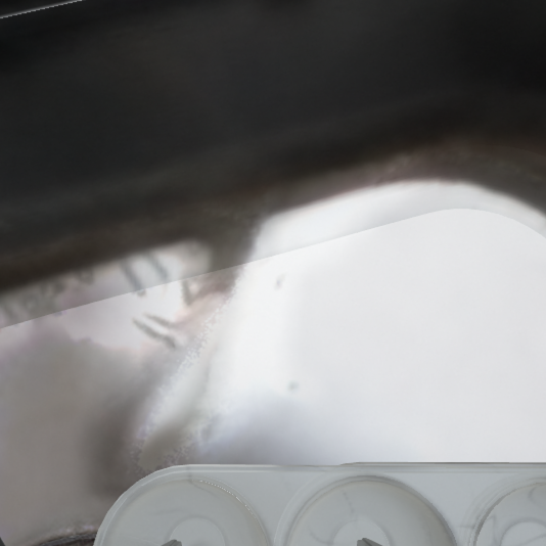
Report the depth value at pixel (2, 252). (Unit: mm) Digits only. 173
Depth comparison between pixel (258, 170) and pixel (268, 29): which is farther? pixel (258, 170)
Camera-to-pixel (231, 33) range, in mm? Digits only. 118
